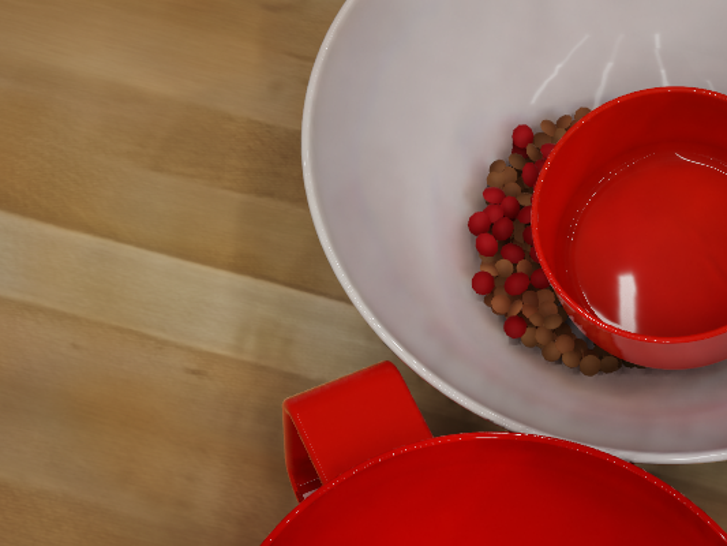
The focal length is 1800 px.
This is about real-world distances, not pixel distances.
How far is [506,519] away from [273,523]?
73mm

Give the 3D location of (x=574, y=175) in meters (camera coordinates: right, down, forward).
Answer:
(0.059, -0.027, 0.505)

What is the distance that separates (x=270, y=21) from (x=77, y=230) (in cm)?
9.4

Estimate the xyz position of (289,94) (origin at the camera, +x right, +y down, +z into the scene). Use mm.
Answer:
(-23, -55, 558)

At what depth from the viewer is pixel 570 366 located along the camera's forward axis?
0.495m

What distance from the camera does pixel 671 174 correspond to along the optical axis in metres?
0.513

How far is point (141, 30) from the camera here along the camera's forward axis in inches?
22.32

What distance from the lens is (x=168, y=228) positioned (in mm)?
536

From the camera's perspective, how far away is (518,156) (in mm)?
525

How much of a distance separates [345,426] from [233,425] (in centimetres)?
8.3

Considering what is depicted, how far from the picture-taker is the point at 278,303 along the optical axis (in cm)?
52.6

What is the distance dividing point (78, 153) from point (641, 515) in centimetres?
21.2

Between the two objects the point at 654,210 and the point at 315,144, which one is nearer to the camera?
the point at 315,144

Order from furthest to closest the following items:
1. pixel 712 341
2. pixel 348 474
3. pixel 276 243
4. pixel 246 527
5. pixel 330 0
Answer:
pixel 330 0 > pixel 276 243 > pixel 246 527 > pixel 712 341 > pixel 348 474

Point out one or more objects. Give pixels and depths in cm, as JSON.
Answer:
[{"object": "red measuring cup", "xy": [664, 221], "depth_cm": 50.8}]

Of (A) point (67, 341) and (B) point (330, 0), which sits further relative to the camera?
(B) point (330, 0)

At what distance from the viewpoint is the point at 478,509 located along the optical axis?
454 mm

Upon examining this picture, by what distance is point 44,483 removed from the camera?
499 millimetres
